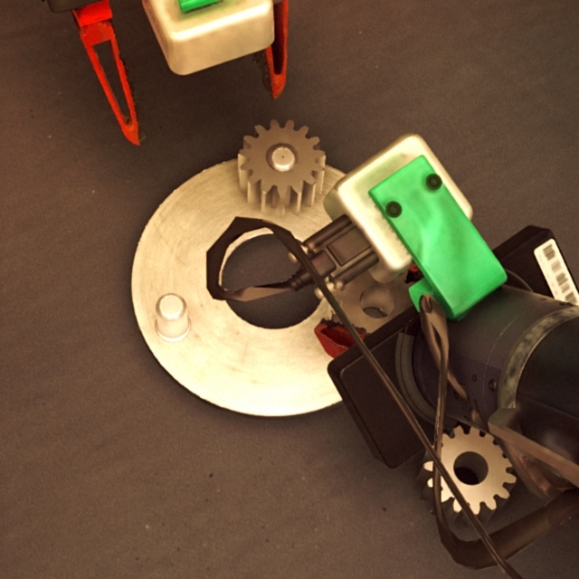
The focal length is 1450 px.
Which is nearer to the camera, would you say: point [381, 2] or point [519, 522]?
Point [519, 522].
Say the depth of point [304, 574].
Roughly 65.5 cm.
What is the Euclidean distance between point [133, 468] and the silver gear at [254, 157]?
Roughly 15.9 cm.
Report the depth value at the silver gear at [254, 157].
Roughly 69.7 cm.
